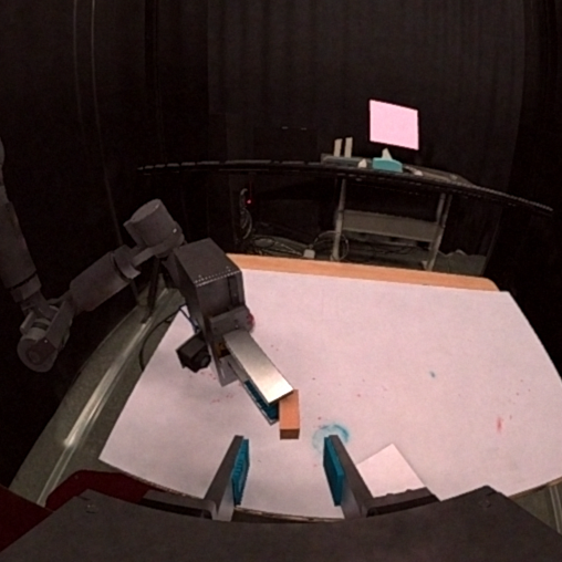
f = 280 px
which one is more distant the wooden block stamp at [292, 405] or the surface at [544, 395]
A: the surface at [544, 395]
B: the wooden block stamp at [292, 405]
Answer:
A
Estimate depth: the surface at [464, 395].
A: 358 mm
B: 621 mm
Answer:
A
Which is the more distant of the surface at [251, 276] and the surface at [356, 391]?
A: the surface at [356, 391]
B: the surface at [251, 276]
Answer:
B
